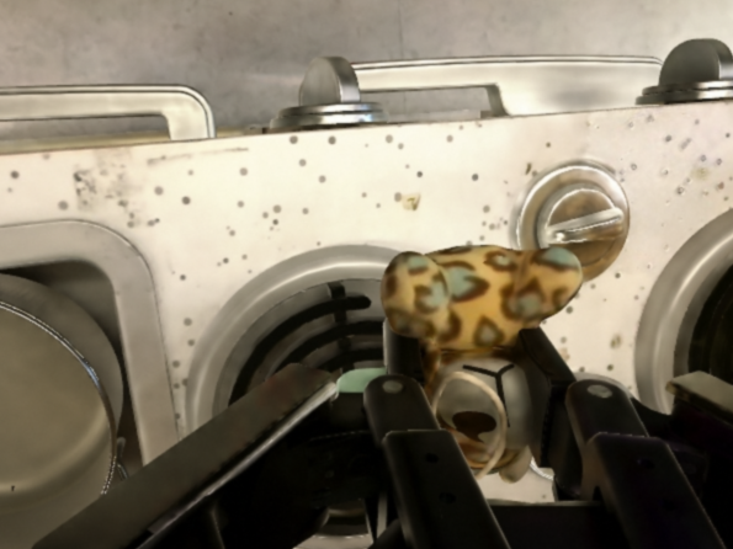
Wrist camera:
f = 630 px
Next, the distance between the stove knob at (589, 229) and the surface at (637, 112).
Roughly 2.3 inches.

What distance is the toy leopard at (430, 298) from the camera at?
Roughly 5.7 inches.

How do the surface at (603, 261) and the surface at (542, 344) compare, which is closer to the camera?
The surface at (542, 344).

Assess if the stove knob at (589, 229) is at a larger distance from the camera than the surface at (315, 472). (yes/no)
Yes.

